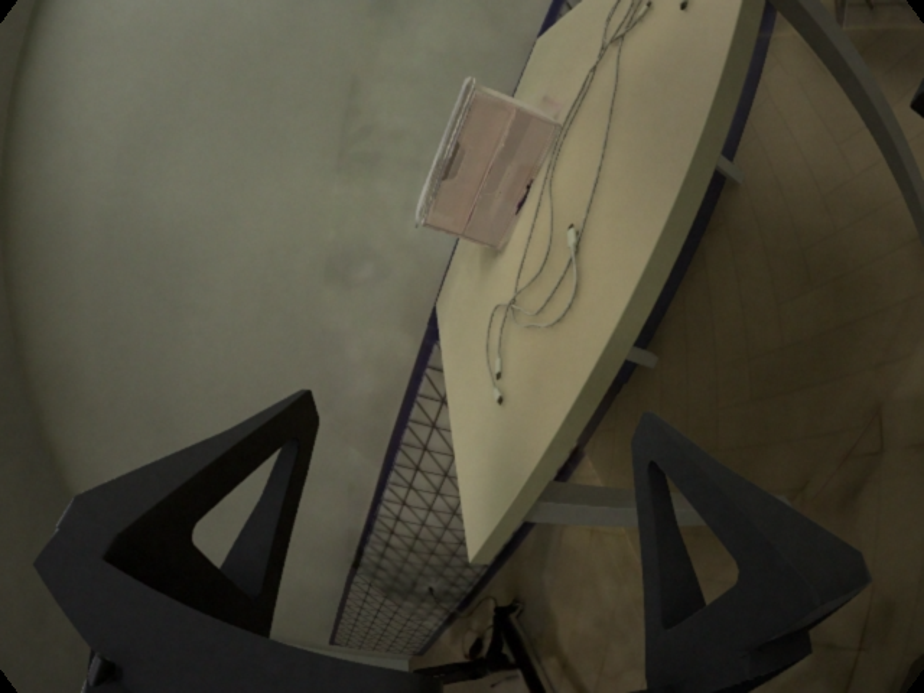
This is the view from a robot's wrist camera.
my fingertips and the white cable at (498, 363), less than 710 millimeters apart? Write 1 for yes and 0 for no.
Answer:
1
Where is point (543, 303) left-right relative to the gripper fingers, and how far?
Answer:
59 millimeters to the right
Camera-to-point (543, 303) range?
Answer:
395 millimeters
